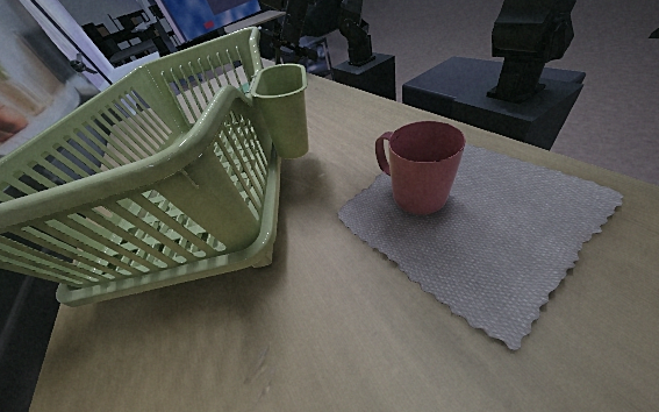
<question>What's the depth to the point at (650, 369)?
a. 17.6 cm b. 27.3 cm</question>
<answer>a</answer>
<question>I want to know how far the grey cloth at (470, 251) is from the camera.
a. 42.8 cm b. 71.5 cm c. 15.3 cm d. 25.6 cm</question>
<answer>d</answer>
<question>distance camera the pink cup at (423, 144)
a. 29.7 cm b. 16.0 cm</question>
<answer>a</answer>
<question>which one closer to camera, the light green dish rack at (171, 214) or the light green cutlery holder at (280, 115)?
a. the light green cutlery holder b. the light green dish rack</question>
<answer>a</answer>
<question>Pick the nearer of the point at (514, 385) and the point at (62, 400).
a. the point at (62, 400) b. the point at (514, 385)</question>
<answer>b</answer>
